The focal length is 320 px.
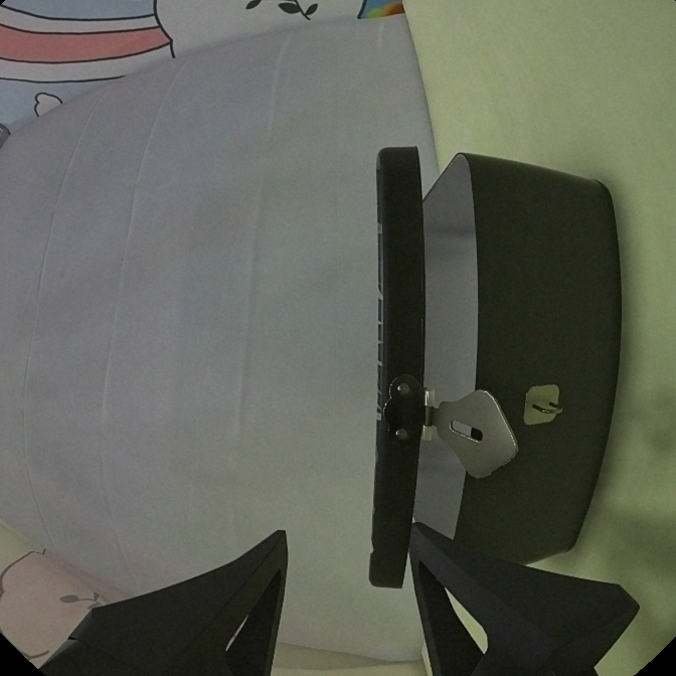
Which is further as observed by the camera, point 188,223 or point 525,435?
point 188,223

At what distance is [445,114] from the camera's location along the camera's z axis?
0.826ft

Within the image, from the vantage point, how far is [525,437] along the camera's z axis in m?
0.089

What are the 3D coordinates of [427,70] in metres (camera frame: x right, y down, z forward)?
(0.109, -0.322, 0.280)

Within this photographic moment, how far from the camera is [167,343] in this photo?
0.329 meters

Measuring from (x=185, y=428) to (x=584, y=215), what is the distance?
368 mm

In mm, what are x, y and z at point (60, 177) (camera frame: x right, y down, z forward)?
(-487, -269, 354)

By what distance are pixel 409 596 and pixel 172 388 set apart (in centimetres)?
35.8

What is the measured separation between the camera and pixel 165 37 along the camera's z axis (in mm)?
330

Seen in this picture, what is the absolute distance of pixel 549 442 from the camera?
9.0 centimetres

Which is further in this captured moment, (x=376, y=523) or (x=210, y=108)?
(x=210, y=108)

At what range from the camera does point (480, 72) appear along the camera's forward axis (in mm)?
162

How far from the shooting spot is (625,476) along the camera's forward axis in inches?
2.99

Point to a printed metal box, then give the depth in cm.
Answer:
(526, 393), 8.8 cm

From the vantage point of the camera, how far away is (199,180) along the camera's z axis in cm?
33.6

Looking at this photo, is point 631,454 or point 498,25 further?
point 498,25

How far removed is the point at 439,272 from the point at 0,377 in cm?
68.1

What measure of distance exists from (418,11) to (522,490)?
51.6 centimetres
